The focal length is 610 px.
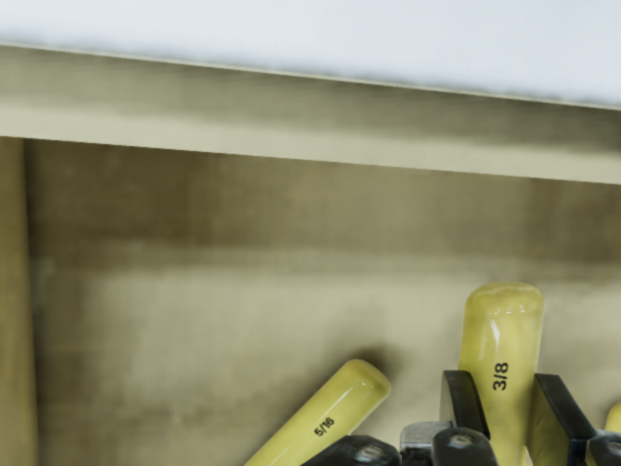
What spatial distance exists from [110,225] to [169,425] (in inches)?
2.85

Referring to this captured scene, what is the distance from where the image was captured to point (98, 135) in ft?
0.320

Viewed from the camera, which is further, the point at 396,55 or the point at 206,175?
the point at 206,175

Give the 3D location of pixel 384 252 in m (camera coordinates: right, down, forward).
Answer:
(0.026, 0.007, 0.210)

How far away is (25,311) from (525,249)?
16.7 centimetres

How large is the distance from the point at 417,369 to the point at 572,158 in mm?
132

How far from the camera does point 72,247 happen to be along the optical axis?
0.198 meters

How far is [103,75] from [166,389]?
5.55 inches

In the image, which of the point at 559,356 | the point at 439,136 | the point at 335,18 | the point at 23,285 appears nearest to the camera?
the point at 335,18

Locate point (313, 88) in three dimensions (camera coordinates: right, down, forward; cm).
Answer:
(0.1, -2.3, 9.9)

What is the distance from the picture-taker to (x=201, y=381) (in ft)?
0.699

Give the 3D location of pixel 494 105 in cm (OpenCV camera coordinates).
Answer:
(3.1, -2.2, 10.3)

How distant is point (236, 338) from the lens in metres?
0.211

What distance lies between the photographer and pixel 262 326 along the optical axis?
0.211 meters

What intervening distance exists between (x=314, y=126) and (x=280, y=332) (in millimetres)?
123

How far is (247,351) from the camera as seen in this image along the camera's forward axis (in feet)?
0.697

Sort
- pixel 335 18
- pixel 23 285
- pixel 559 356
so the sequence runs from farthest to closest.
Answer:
pixel 559 356 > pixel 23 285 > pixel 335 18

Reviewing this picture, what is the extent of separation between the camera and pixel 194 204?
0.199 meters

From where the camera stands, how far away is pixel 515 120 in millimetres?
104

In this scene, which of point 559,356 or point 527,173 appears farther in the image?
point 559,356

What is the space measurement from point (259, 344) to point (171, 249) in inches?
1.72

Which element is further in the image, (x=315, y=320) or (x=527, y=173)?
(x=315, y=320)

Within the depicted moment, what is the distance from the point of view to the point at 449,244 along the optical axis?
0.212 m
